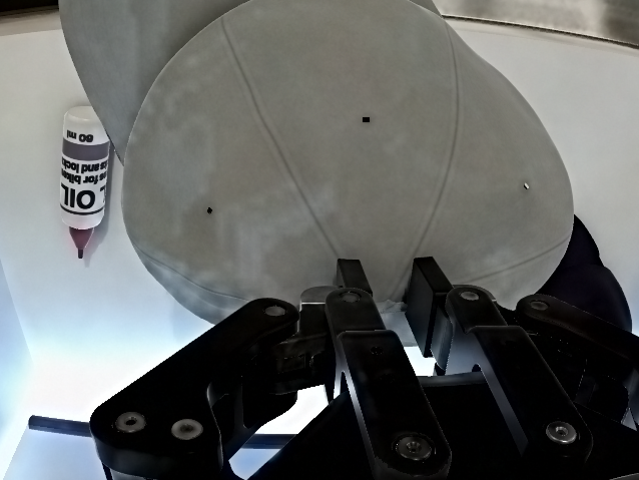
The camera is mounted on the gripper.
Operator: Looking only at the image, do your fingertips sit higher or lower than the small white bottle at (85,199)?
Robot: The fingertips are lower in the image.
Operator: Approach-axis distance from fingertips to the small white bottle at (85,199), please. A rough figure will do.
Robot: Around 24cm forward.
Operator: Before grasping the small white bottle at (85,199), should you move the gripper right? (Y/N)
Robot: N.
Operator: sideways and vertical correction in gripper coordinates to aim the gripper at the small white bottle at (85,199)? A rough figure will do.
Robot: It's 20cm left and 4cm down.
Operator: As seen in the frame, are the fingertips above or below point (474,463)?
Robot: In the frame, the fingertips are above point (474,463).
